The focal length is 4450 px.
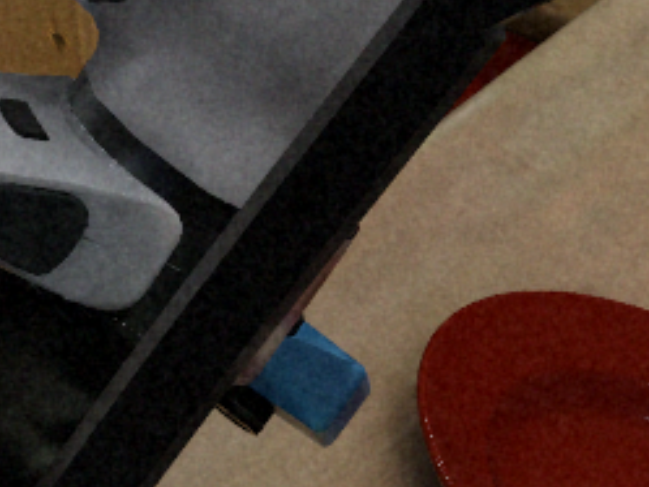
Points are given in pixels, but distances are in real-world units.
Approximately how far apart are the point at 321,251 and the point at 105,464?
0.103ft

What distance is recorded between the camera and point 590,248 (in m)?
1.83

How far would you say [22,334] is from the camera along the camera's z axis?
3.915 feet

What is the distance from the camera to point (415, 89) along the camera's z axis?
38.7 centimetres

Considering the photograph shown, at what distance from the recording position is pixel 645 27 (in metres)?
2.02

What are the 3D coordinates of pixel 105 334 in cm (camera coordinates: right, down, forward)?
(-5.9, 2.4, 119.2)

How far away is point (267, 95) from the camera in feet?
3.82

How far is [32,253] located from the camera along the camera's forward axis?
1.16 metres

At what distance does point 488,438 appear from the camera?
5.407ft

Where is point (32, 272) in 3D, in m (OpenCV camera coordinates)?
(-0.076, 0.008, 1.165)

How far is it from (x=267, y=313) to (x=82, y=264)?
770mm

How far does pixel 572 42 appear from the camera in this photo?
197.5 centimetres

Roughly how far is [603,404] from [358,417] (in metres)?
0.13

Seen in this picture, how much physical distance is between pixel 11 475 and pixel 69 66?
121.6cm

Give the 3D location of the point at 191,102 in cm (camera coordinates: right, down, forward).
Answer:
(-3.5, -3.7, 116.9)

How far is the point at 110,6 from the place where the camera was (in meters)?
1.18
